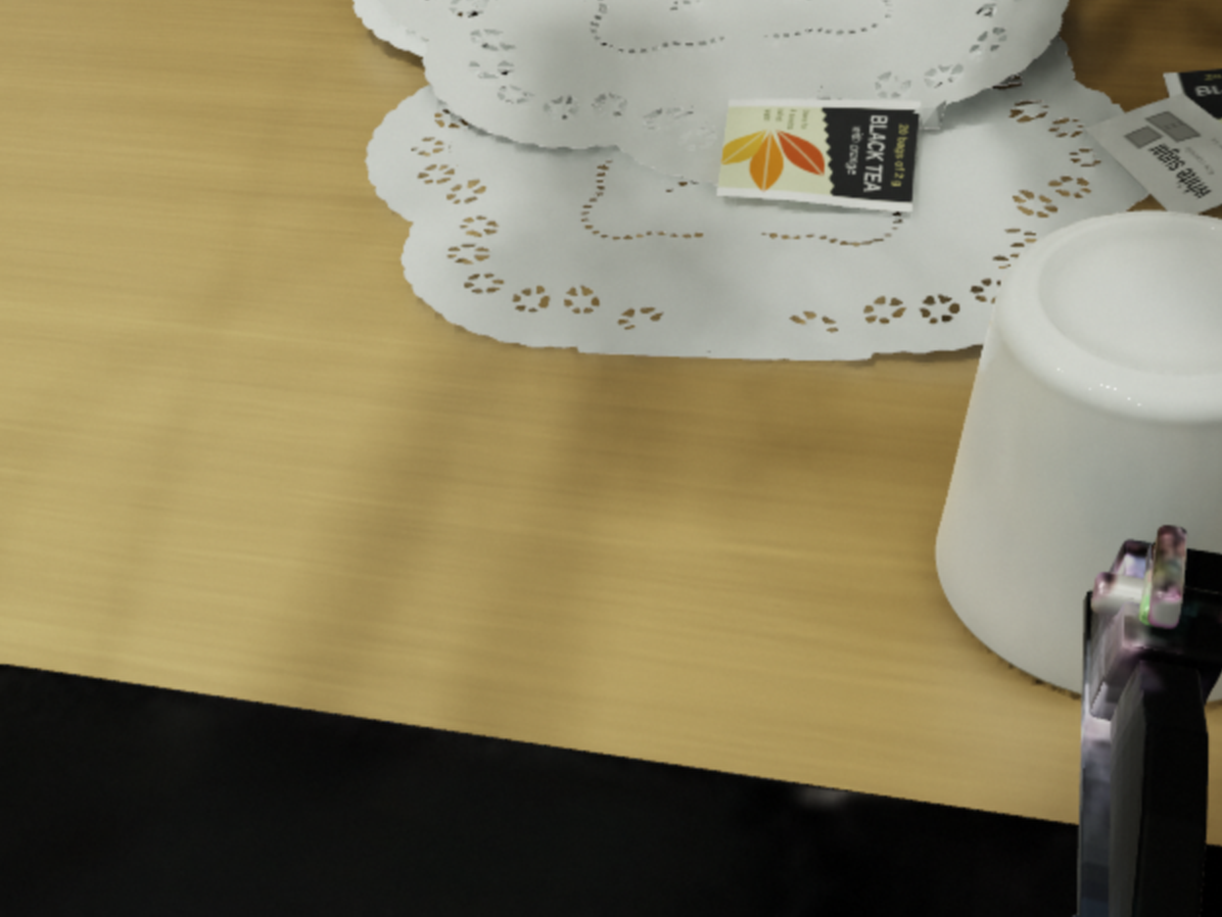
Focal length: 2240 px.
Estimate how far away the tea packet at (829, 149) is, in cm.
70.4
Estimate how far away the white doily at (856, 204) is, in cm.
69.5
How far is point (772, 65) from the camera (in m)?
0.77
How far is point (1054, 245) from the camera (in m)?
0.54
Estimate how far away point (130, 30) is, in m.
0.85
